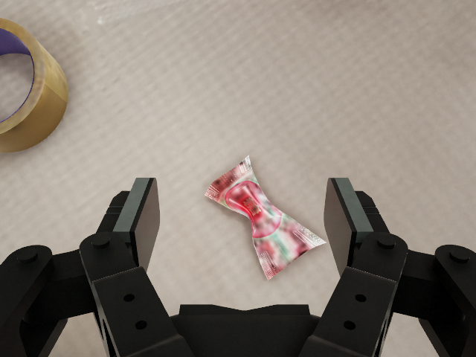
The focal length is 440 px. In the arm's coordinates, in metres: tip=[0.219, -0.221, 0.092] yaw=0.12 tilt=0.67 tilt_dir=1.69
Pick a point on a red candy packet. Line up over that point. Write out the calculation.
Red candy packet: at (283, 247)
Where the gripper would land: (240, 226)
Gap right in the image ≈ 0.032 m
Gap up in the image ≈ -0.016 m
Image right, in the arm's axes = (cos(yaw), sin(yaw)) = (cos(0.12), sin(0.12)) = (0.993, 0.120)
Image up, in the arm's axes = (-sin(yaw), cos(yaw)) = (-0.120, 0.993)
Move = gap right · image right + gap up · image up = 0.032 · (0.993, 0.120) + (-0.016) · (-0.120, 0.993) = (0.034, -0.012) m
Target = tip + move = (0.219, -0.221) + (0.034, -0.012) = (0.253, -0.233) m
Distance to move = √(0.034² + (-0.012)²) = 0.036 m
Lined up before moving (within 0.02 m)? 0.036 ≥ 0.02, so no
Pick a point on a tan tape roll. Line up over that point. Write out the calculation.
Tan tape roll: at (51, 83)
Where the gripper would land: (240, 226)
Gap right in the image ≈ -0.138 m
Gap up in the image ≈ 0.102 m
Image right, in the arm's axes = (cos(yaw), sin(yaw)) = (cos(0.12), sin(0.12)) = (0.993, 0.120)
Image up, in the arm's axes = (-sin(yaw), cos(yaw)) = (-0.120, 0.993)
Move = gap right · image right + gap up · image up = -0.138 · (0.993, 0.120) + 0.102 · (-0.120, 0.993) = (-0.149, 0.085) m
Target = tip + move = (0.219, -0.221) + (-0.149, 0.085) = (0.070, -0.136) m
Distance to move = √((-0.149)² + 0.085²) = 0.172 m
Lined up before moving (within 0.02 m)? 0.172 ≥ 0.02, so no
